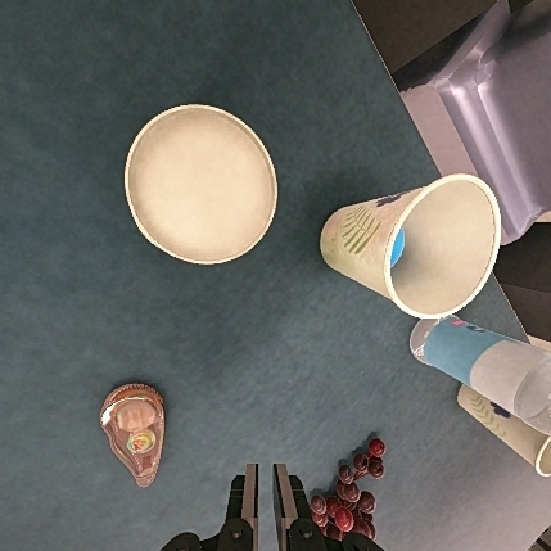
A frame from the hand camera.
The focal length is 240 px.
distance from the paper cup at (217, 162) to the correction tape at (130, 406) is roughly 170 millimeters
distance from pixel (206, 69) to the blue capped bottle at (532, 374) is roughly 290 millimeters
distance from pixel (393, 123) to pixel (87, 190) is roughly 220 millimeters
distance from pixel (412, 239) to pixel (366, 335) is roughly 101 millimeters
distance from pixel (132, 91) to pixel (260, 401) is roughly 241 millimeters
